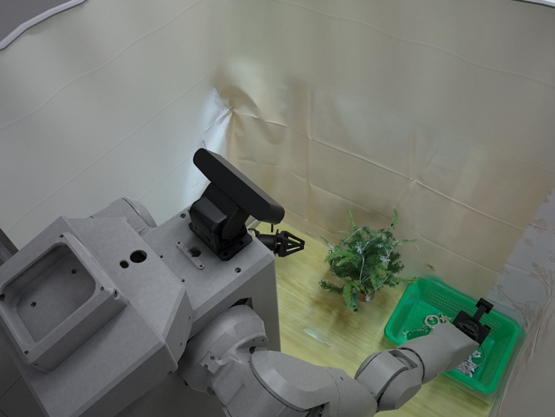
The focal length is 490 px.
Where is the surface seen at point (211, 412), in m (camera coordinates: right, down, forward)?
(-0.133, 0.413, 0.988)

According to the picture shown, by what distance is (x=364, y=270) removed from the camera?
1470 mm

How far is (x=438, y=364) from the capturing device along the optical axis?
1173mm

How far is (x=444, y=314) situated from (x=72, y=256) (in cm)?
133.3

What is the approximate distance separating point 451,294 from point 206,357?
1107mm

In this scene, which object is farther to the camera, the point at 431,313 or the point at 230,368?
the point at 431,313

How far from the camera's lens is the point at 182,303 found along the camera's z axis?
25.89 inches

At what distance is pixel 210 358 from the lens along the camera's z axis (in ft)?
2.40

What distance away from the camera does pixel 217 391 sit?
729mm

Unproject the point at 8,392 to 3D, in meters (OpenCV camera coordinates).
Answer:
(-1.257, 0.859, 2.286)

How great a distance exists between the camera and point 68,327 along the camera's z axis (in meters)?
0.57

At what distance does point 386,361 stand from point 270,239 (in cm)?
69.7

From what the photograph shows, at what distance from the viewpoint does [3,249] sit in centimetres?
111.7

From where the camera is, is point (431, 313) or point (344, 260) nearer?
point (344, 260)

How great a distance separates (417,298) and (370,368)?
2.267 ft

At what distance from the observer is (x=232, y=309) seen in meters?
0.78

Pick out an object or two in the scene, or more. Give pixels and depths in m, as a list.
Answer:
- green plastic basket (414, 299): 1.680 m
- small green artificial tree (378, 275): 1.483 m
